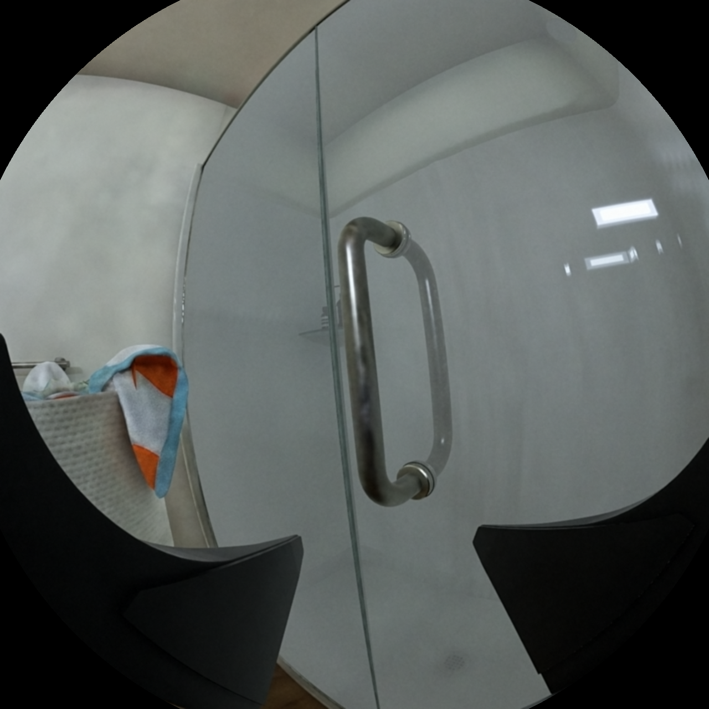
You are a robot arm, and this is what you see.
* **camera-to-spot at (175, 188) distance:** 76.3 cm.
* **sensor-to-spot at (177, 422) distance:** 33.8 cm.
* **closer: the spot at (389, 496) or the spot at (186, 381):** The spot at (389, 496).
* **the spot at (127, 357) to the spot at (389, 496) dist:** 40.4 cm.
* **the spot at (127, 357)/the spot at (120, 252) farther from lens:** The spot at (120, 252).
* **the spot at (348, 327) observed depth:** 16.5 cm.
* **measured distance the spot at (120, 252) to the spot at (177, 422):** 74.0 cm.
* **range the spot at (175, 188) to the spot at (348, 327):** 111.5 cm.
